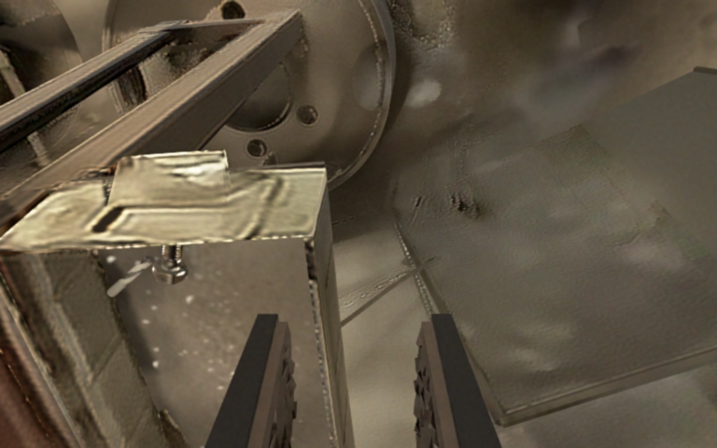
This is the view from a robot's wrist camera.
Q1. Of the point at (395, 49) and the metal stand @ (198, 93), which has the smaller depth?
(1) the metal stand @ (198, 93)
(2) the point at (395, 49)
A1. 1

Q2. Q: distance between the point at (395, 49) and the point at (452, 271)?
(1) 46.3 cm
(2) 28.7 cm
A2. 1

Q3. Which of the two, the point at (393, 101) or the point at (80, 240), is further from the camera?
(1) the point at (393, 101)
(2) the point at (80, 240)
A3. 1

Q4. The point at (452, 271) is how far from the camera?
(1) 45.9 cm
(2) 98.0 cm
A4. 2

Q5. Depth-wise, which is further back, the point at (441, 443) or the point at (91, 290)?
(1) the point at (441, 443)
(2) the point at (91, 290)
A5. 2

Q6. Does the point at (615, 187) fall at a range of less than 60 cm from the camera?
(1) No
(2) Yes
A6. 1

